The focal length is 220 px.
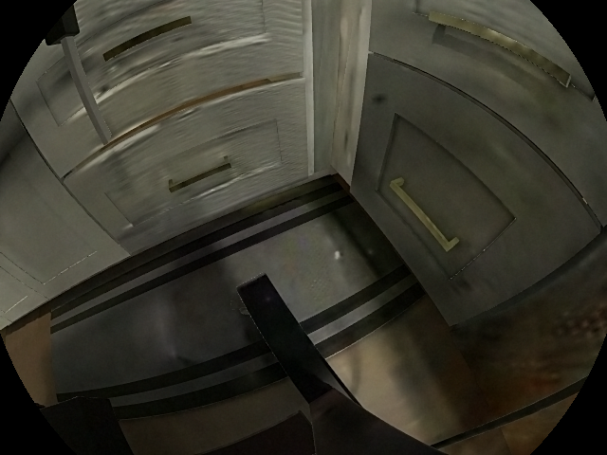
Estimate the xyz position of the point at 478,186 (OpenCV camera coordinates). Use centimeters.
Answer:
(21.7, -5.1, 21.2)

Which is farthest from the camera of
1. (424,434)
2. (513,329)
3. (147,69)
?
(424,434)

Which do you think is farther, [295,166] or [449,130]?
[295,166]

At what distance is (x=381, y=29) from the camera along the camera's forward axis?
21.3cm

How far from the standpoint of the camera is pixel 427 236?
34.1 cm

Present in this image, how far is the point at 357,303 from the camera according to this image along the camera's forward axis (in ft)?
1.613

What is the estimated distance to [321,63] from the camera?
353 mm

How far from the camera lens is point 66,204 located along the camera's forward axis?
0.265 metres

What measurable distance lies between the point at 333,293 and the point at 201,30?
0.584 m

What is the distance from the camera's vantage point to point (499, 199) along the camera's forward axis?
0.188m

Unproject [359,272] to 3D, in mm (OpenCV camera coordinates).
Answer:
(142, 113, 538)

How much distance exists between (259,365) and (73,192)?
53.7 cm

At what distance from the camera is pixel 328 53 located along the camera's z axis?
1.115 ft

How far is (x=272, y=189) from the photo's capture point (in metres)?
0.539

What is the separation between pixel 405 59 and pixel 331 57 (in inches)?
7.68

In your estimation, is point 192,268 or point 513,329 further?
point 192,268

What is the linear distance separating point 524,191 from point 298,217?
21.79 inches

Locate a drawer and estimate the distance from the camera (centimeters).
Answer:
(446, 181), 26.1 centimeters
